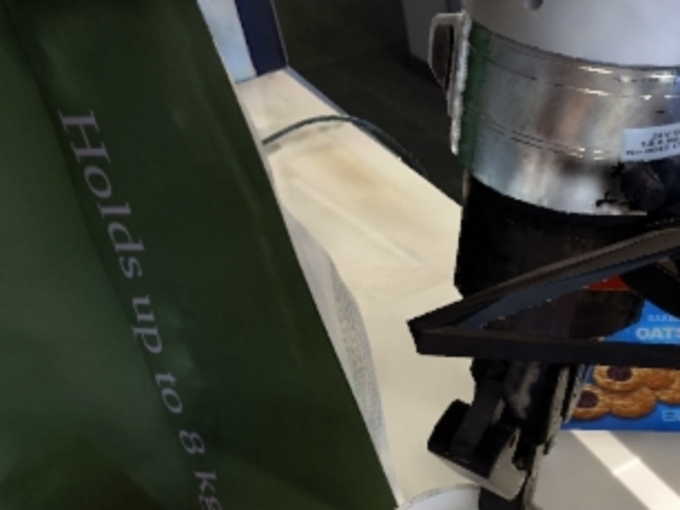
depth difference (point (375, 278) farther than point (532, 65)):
72.5 cm
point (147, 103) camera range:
44.9 cm
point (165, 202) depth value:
47.3 cm
